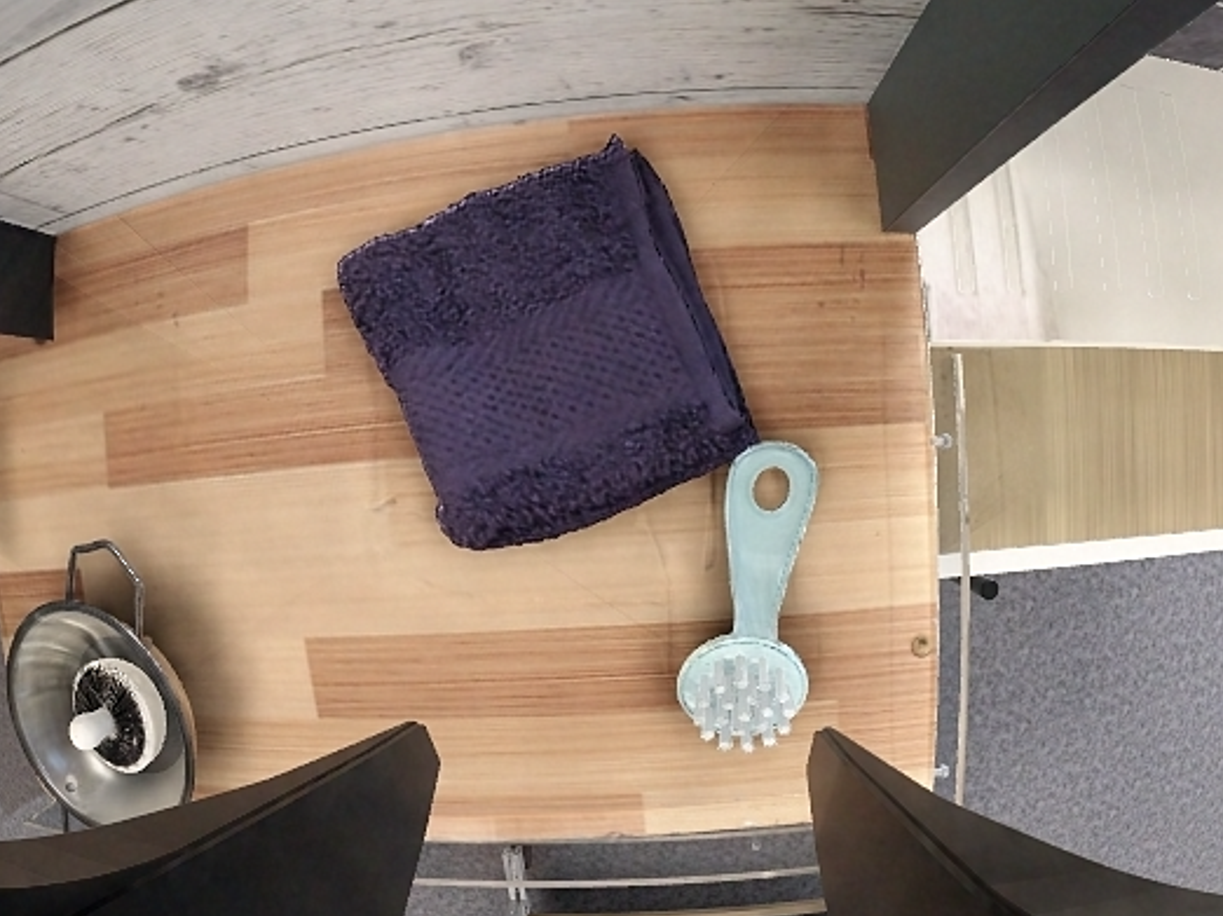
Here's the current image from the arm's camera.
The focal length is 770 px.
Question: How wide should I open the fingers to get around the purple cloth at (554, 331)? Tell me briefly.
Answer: To fit around the purple cloth at (554, 331), the fingers should spread 102 mm.

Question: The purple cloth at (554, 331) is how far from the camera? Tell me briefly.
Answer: From the viewpoint of this photo, the purple cloth at (554, 331) is 229 mm away.

